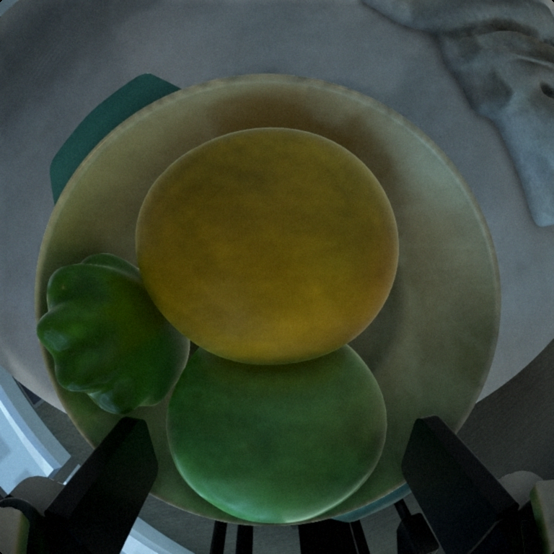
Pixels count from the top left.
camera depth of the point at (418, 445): 2in
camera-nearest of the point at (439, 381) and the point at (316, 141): the point at (316, 141)
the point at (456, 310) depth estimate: 3in
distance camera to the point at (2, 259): 4in
